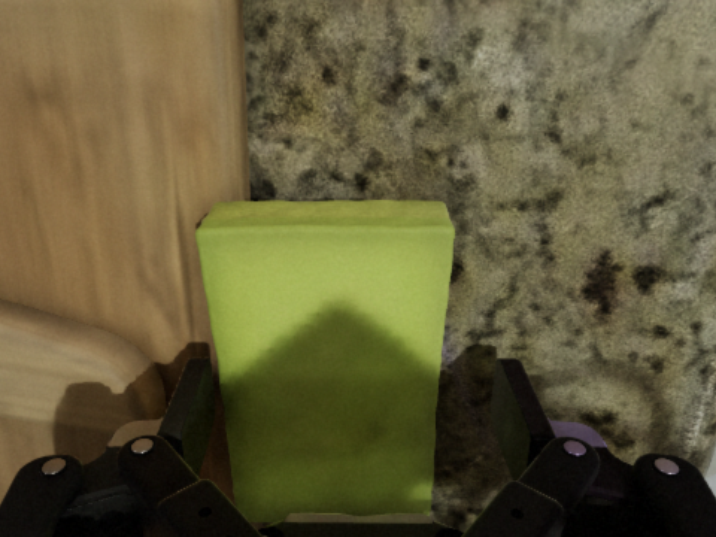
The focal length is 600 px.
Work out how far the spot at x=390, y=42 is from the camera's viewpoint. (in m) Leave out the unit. 0.166
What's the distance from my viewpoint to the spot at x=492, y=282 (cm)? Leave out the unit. 18.9
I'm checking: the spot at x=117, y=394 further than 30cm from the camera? No.
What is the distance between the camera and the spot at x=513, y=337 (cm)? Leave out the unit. 19.5
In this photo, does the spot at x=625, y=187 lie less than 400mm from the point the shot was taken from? Yes.
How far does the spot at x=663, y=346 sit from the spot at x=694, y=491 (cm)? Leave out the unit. 6.8
